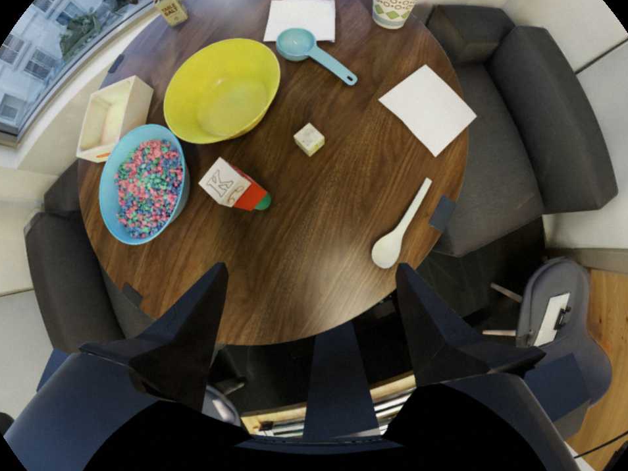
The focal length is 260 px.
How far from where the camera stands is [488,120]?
94.0 cm

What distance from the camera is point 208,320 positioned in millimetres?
103

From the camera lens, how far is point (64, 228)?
0.87 metres

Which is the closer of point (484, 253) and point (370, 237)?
point (370, 237)

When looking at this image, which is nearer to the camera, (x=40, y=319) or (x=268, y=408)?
(x=40, y=319)

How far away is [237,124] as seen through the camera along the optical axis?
350 mm

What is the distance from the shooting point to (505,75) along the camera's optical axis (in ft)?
2.72

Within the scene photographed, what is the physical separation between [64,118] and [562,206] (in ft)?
7.62

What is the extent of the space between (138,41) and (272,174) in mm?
496

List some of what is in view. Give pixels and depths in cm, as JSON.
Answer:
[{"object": "teal scoop", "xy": [301, 46], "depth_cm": 34.1}, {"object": "yellow bowl", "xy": [235, 85], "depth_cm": 35.0}, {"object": "white napkin", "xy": [422, 112], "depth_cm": 33.4}, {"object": "white spoon", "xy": [382, 257], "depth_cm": 33.8}, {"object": "wooden box", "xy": [128, 113], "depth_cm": 31.0}, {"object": "salt jar", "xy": [178, 12], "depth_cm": 32.8}]

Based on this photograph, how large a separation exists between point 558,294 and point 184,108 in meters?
1.62

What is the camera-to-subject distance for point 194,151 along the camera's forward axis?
35.7cm

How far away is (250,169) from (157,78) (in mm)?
296

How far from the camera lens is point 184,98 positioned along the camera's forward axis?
32.1cm

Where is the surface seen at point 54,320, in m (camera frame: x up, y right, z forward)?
(-0.387, -1.216, 0.710)

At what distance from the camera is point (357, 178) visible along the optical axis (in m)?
0.34

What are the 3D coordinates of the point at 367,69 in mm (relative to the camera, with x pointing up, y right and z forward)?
(263, 84, 341)

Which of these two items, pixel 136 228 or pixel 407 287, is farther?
pixel 136 228
